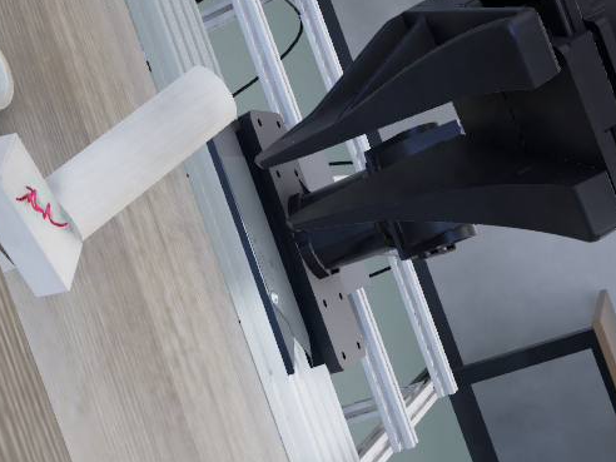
The camera is separated from the point at <331, 321> by 707 millimetres.
For the flat wooden block @ <49, 241> versus the point at <579, 212>, the deeper object is the flat wooden block @ <49, 241>.
The wooden cylinder @ <113, 158> sits 408 millimetres from the camera.
Between the point at <257, 436> and the point at <77, 418>, the one closer to the camera is the point at <77, 418>.
Judging by eye, the point at <183, 139> is 423 millimetres from the camera.
For the point at <185, 143> versus the point at <90, 10>, closer to the camera is the point at <185, 143>.
